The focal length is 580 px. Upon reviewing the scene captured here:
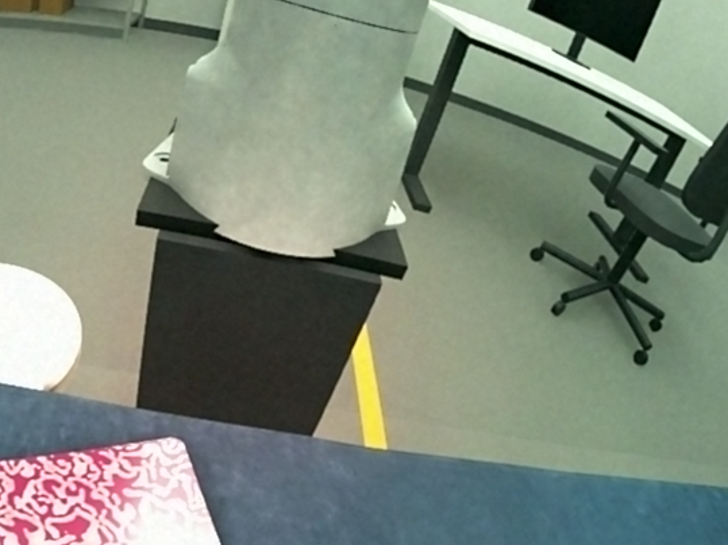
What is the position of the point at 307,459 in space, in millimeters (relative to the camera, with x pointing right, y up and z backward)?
(-22, -77, -229)

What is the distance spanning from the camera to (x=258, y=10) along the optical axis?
0.288 meters

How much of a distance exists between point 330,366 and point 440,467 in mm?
159

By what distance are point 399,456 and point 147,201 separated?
0.210 m

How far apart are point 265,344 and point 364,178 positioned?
0.128 m

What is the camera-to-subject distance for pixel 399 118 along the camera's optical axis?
13.73 inches

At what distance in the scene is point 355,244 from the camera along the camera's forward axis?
368mm

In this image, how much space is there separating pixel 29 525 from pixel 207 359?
0.232 meters

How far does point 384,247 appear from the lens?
0.378 metres

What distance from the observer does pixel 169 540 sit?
0.549ft

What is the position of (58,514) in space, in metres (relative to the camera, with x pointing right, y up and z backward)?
(-0.098, -0.078, -0.158)

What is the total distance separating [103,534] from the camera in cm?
15.9

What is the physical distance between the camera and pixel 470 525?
23.0 centimetres

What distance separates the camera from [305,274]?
351mm

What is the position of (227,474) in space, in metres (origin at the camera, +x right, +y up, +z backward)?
(-0.052, -0.078, -0.209)

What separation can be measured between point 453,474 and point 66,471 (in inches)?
6.53

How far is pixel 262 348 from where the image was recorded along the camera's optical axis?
1.252ft

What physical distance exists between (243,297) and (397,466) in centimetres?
16.0
